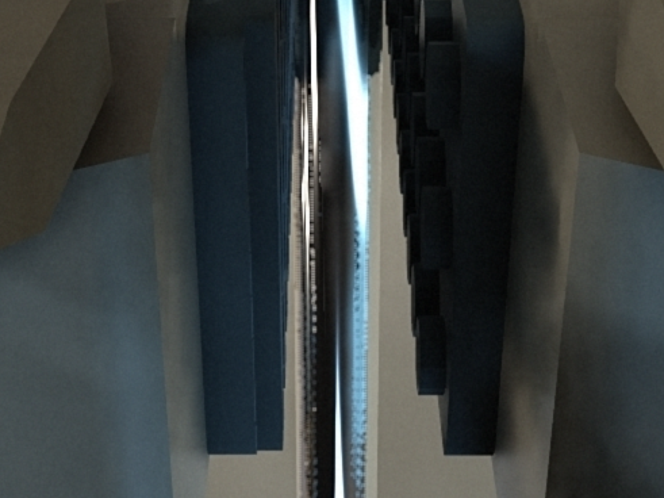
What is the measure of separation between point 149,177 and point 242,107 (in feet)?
0.040

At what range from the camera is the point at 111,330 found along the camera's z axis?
43 millimetres

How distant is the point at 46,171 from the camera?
0.119 feet

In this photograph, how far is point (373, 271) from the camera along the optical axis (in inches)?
3.80

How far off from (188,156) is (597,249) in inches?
0.66

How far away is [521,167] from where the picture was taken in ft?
0.174

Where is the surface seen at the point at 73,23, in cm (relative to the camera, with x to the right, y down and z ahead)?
(-0.6, -0.6, 3.8)

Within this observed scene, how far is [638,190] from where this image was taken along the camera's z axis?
4.1cm

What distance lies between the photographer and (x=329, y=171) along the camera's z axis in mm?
93

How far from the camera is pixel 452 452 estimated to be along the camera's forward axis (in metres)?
0.061

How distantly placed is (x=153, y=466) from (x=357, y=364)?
0.053 m

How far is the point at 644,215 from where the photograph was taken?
0.134ft

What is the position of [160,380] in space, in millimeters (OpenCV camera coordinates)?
(-5, 4, 45)

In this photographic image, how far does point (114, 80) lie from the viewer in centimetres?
4.5

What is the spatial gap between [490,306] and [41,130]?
26 mm

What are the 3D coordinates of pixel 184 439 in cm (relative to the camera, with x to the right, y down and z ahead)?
(-0.5, 0.6, 5.1)
